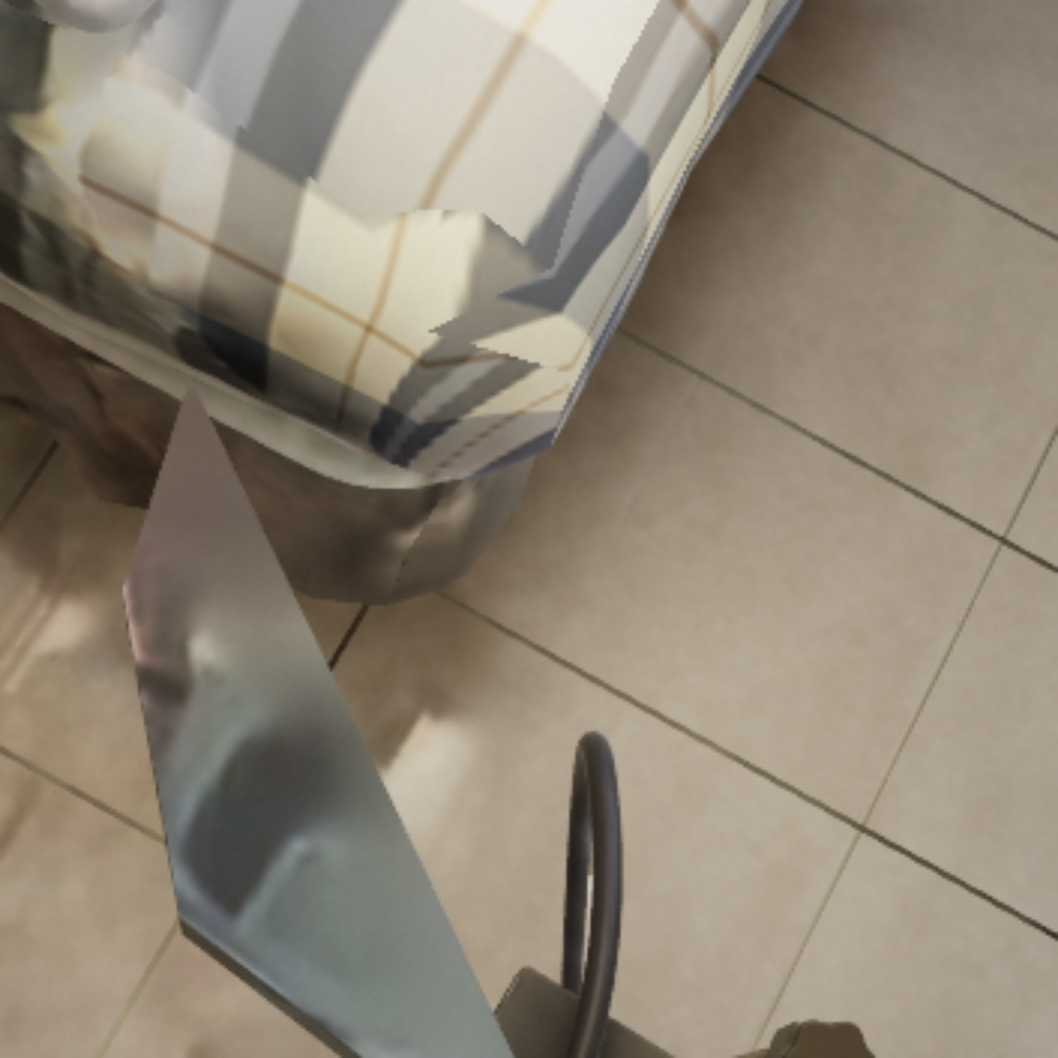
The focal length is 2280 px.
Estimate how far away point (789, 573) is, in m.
2.105
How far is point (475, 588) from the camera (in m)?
2.062
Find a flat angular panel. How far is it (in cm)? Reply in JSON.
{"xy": [304, 855], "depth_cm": 114.1}
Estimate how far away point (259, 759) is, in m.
1.153
